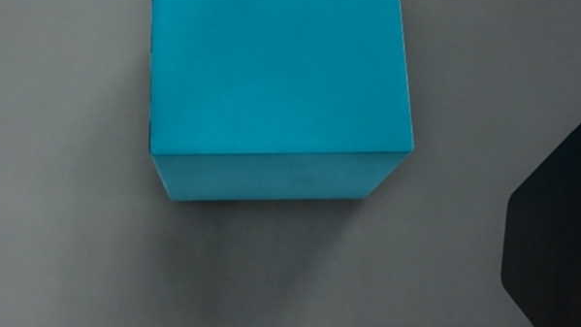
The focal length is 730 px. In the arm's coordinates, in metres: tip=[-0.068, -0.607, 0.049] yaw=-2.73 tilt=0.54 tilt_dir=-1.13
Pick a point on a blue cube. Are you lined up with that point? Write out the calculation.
Blue cube: at (309, 69)
Spot straight below the gripper: (223, 271)
Gap right in the image ≈ 0.014 m
Gap up in the image ≈ 0.028 m
Image right, in the arm's axes = (cos(yaw), sin(yaw)) = (cos(-2.73), sin(-2.73)) = (-0.916, -0.400)
Image up, in the arm's axes = (-sin(yaw), cos(yaw)) = (0.400, -0.916)
Move = gap right × image right + gap up × image up = 0.014 × (-0.916, -0.400) + 0.028 × (0.400, -0.916) = (-0.002, -0.031) m
Target = tip + move = (-0.068, -0.607) + (-0.002, -0.031) = (-0.070, -0.638) m
Length of the move = √((-0.002)² + (-0.031)²) = 0.031 m
Lined up (within 0.02 m)? 0.031 ≥ 0.02, so no
